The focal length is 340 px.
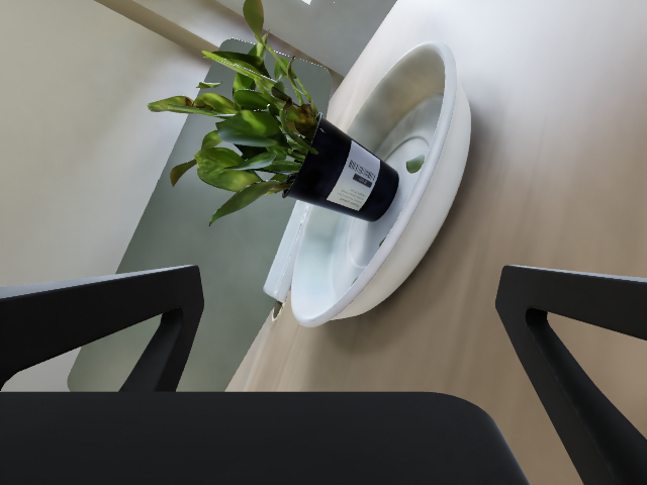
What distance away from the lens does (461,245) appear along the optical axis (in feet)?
0.74

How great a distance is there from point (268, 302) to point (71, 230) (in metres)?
0.86

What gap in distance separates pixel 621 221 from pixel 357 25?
1172 mm

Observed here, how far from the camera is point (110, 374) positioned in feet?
1.83

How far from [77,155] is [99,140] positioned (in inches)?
3.29

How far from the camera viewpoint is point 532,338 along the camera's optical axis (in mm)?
85

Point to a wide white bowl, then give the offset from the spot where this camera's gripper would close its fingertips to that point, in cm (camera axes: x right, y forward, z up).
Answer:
(417, 213), offset (5.4, 11.9, 3.2)

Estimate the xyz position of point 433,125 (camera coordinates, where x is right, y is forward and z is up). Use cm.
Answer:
(10.6, 32.4, 11.3)

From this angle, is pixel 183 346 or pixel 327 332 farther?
pixel 327 332

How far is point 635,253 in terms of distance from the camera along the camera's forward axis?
13.0 cm

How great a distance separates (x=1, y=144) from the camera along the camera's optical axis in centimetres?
106.0

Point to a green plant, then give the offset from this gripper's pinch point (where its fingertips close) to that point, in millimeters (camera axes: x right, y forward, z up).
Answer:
[331,161], offset (-1, 213, 89)

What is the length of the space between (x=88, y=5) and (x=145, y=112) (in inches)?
16.00

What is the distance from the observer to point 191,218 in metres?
0.62

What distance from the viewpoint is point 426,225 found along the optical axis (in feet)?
0.76

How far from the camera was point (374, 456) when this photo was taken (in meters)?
0.02

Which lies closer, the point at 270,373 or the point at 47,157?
the point at 270,373

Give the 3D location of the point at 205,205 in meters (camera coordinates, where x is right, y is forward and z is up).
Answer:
(-0.221, 0.631, 0.069)

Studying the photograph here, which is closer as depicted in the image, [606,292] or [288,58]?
[606,292]
